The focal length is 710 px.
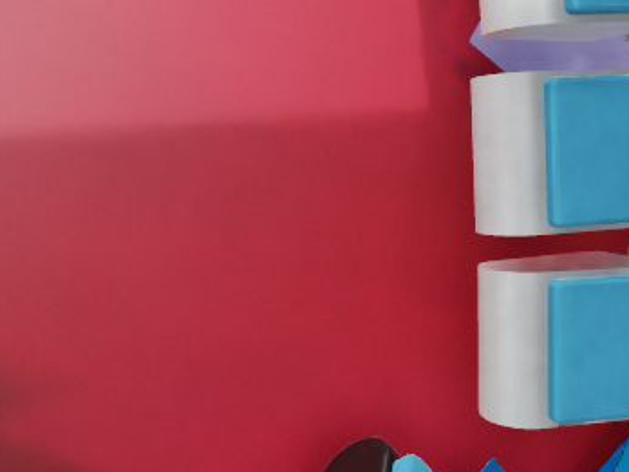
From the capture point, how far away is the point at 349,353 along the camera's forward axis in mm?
122

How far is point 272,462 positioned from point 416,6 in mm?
82

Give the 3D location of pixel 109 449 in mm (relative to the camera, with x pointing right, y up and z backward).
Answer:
(-30, -31, -107)

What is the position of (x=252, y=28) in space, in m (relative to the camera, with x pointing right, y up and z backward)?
(-0.010, 0.034, -0.114)

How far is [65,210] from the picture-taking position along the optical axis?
0.104 metres

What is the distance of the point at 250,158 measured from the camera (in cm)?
11.5

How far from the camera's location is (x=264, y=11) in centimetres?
11.5

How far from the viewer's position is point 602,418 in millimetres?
109

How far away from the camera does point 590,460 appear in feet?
0.470

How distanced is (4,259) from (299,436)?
5.3 cm

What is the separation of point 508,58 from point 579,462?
8.0 centimetres

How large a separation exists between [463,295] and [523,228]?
2.9cm

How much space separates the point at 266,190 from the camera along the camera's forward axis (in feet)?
0.380

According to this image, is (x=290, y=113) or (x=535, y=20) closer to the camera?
(x=535, y=20)

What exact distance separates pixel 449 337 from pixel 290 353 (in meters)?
0.031

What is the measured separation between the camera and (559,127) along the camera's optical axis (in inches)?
4.00

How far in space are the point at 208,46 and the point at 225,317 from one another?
4.3cm

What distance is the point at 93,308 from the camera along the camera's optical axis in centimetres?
10.6

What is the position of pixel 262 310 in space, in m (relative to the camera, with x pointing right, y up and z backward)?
(-0.008, -0.012, -0.116)
